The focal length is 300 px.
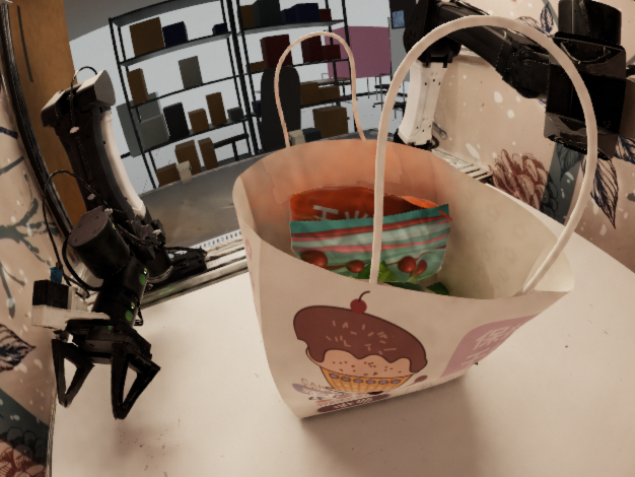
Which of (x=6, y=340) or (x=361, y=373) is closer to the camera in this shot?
(x=361, y=373)

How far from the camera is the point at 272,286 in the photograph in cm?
15.9

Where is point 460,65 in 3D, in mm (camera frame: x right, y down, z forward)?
(435, -530, 724)

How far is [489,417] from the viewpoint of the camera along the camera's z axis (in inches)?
10.40

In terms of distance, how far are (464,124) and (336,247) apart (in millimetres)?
833

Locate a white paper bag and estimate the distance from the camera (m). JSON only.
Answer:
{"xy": [336, 362], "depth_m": 0.154}

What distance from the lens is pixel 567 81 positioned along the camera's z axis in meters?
0.150

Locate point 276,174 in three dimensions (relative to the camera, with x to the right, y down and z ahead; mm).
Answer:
(-40, -63, 281)

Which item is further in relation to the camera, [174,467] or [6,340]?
[6,340]

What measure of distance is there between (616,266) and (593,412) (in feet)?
1.210

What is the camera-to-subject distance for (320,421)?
0.992ft

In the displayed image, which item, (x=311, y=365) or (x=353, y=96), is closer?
(x=311, y=365)

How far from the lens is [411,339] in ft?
0.440

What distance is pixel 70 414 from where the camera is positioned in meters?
0.293

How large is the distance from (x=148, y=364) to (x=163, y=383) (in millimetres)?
129

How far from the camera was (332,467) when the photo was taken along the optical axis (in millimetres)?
253

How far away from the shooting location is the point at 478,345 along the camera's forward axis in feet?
0.477

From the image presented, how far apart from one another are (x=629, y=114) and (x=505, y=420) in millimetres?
344
